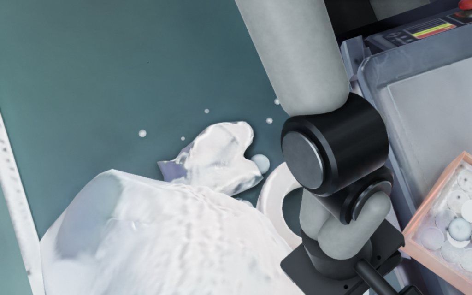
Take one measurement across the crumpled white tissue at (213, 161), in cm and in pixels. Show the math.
Real span ≈ 10.3 cm
Edges: (161, 172), (243, 155)
Span in the image = √((243 − 161)² + (172 − 155)²) = 84 px
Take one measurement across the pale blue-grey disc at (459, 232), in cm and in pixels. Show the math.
Real span ≈ 2.6 cm
Edges: (459, 218), (459, 241)
Span in the image = 241 − 218 = 23 px
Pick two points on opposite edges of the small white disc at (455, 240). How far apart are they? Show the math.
Real span ≈ 2.3 cm
Edges: (446, 236), (466, 245)
Span in the image = √((466 − 446)² + (245 − 236)²) = 22 px
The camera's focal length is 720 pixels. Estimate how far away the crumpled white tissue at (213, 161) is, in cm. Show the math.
Distance from the camera = focal length × real span ÷ span in the image = 720 × 10.3 ÷ 84 = 88.3 cm
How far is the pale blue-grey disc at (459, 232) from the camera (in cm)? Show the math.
Distance from the camera = focal length × real span ÷ span in the image = 720 × 2.6 ÷ 23 = 81.4 cm
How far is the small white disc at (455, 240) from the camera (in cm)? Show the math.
Distance from the camera = focal length × real span ÷ span in the image = 720 × 2.3 ÷ 22 = 75.3 cm
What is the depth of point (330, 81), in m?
0.509
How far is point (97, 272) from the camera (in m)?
0.719
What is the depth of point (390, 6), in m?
1.547
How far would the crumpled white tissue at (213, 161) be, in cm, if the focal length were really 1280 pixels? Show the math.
Distance from the camera = focal length × real span ÷ span in the image = 1280 × 10.3 ÷ 84 = 157.0 cm
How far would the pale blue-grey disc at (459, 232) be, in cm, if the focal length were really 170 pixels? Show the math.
Distance from the camera = focal length × real span ÷ span in the image = 170 × 2.6 ÷ 23 = 19.2 cm
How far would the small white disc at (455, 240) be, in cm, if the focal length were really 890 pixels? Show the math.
Distance from the camera = focal length × real span ÷ span in the image = 890 × 2.3 ÷ 22 = 93.0 cm
